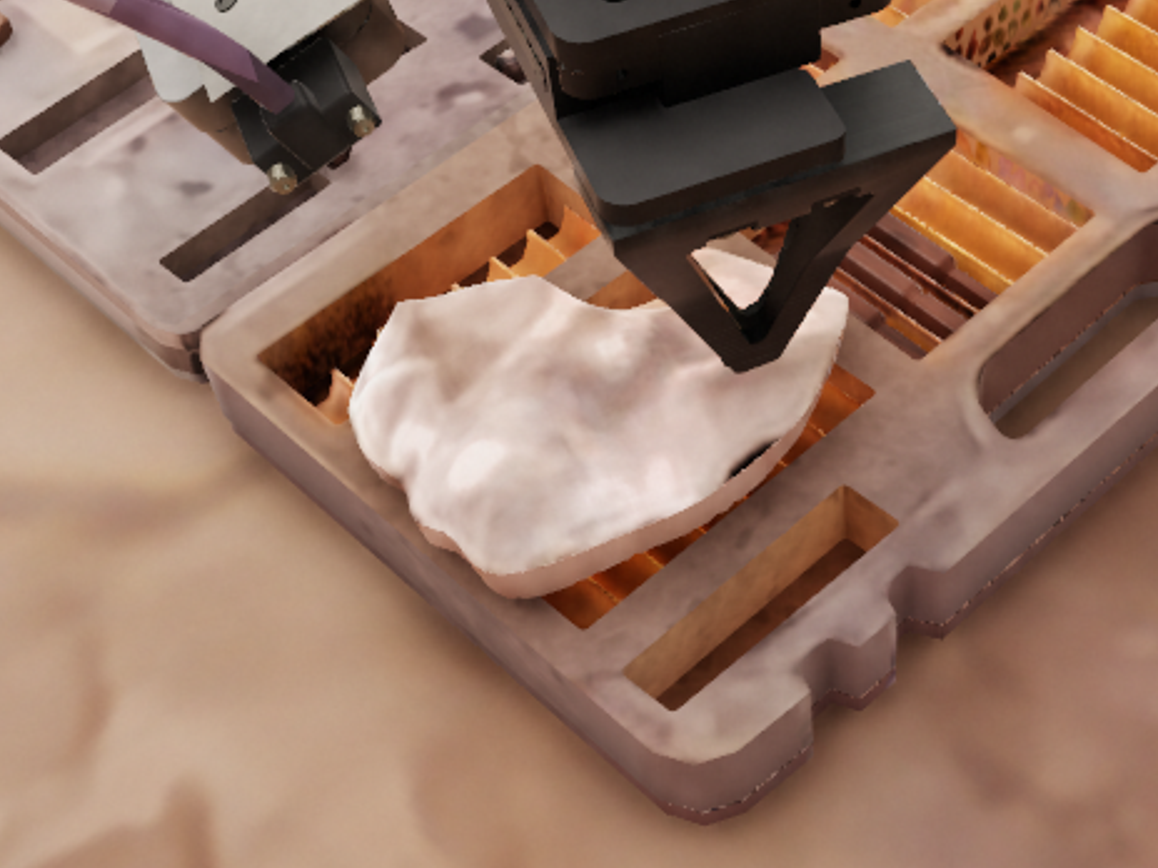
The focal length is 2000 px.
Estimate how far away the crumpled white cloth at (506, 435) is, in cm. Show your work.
True size: about 10.6 cm
Edges: (351, 429), (790, 447)
Apparent size = sqrt((790 - 351)^2 + (447 - 429)^2) = 439 px
Depth = focal length * true size / apparent size = 2000 * 10.6 / 439 = 48.3 cm
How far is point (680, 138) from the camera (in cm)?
35.6
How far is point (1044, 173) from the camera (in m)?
0.54
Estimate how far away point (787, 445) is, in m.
0.48
